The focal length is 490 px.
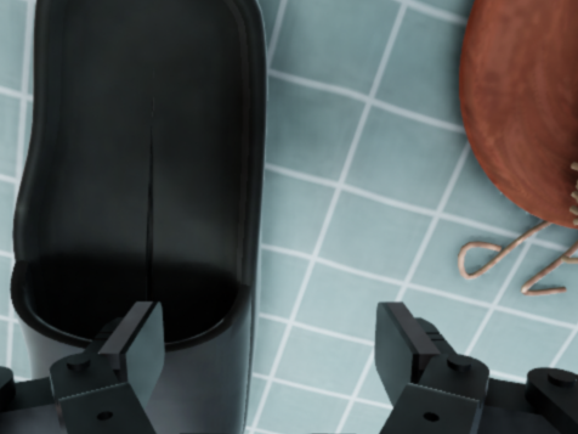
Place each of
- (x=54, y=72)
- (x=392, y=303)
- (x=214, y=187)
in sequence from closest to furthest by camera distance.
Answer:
(x=392, y=303) < (x=54, y=72) < (x=214, y=187)

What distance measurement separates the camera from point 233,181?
19.5 cm

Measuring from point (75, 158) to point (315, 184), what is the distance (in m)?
0.102

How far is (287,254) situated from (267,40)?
0.096 metres

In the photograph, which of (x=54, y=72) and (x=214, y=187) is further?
(x=214, y=187)

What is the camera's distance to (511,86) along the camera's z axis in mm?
206

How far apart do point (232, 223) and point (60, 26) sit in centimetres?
9.3

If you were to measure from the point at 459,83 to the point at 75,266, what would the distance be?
0.585 feet

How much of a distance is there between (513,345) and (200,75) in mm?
207

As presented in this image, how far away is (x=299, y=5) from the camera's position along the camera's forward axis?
0.653 feet

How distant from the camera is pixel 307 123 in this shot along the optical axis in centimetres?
21.6

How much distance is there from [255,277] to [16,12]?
0.465ft

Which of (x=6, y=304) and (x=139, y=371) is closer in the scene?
(x=139, y=371)

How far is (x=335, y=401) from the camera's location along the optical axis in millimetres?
274

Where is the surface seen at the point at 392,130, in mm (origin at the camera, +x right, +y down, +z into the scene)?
(44, -37, 218)

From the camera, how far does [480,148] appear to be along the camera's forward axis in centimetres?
21.5

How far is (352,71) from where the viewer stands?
20.9 cm

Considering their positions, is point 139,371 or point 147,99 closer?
point 139,371

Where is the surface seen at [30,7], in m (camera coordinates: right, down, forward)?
(-0.102, -0.082, 0.195)

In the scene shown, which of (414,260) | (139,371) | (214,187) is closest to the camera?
(139,371)

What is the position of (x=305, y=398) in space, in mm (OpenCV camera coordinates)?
(9, 102, 272)

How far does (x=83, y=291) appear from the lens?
217 mm

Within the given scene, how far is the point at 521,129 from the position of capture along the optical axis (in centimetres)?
21.3
